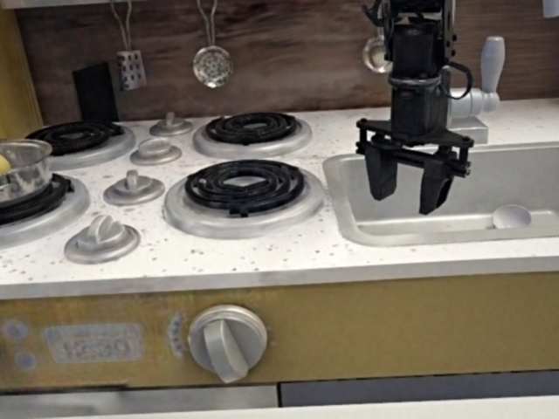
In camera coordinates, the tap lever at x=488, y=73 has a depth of fifty-three centimetres.
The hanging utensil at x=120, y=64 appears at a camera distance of sixty-two centimetres.
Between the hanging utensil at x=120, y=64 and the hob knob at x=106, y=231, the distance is thirty centimetres.
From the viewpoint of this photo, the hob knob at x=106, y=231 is thirty-nine centimetres away.
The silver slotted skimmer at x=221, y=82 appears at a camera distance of sixty-two centimetres.
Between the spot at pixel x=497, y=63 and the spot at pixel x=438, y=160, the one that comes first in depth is the spot at pixel x=438, y=160.
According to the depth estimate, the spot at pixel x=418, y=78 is thirty-nine centimetres from the camera.
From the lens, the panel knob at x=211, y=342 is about thirty-five centimetres away.
